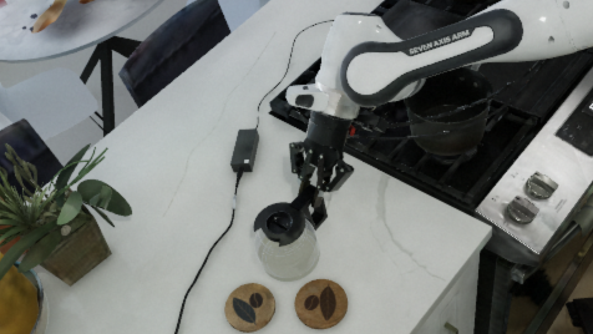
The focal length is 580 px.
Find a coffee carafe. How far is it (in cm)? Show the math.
Pixel: (290, 248)
Endpoints: (277, 203), (312, 271)
Size in pixels = √((312 − 277)² + (271 − 203)²) = 76 px
Physical size ≈ 14.0 cm
Depth = focal length × physical size ÷ size in pixels = 580 × 14.0 ÷ 76 = 106.8 cm
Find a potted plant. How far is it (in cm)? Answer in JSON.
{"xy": [76, 233], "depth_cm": 117.4}
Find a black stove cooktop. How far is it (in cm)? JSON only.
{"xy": [380, 156], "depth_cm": 125.1}
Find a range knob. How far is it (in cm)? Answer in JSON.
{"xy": [542, 191], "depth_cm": 110.4}
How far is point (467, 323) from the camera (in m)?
1.337
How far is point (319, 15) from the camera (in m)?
1.690
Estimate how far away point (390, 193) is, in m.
1.205
